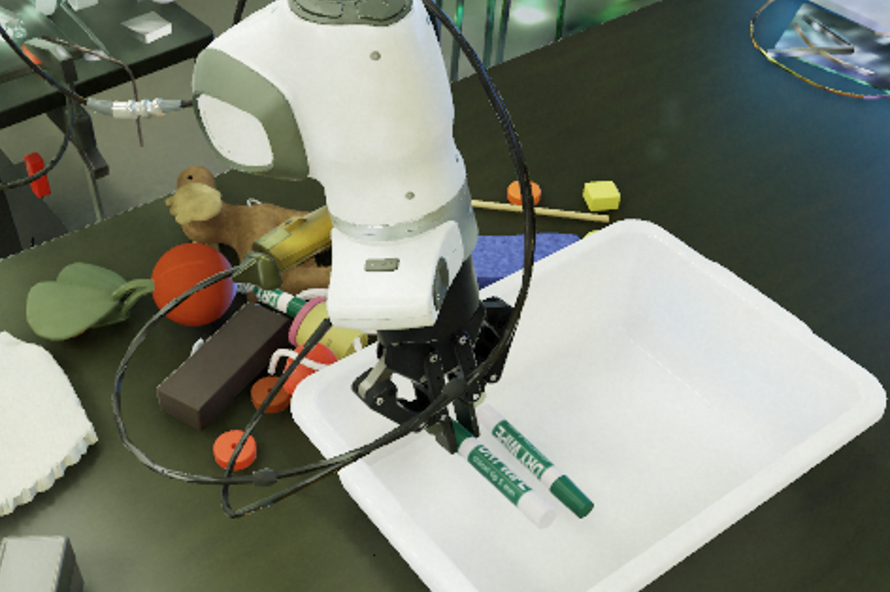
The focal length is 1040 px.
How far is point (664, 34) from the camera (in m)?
1.34
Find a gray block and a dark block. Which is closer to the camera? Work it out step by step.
Gray block: at (31, 562), depth ≈ 71.0 cm
Dark block: at (236, 364), depth ≈ 88.2 cm
Compare the depths: 71.0 < 88.2
Closer: gray block
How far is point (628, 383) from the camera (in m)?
0.90
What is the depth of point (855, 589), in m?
0.76
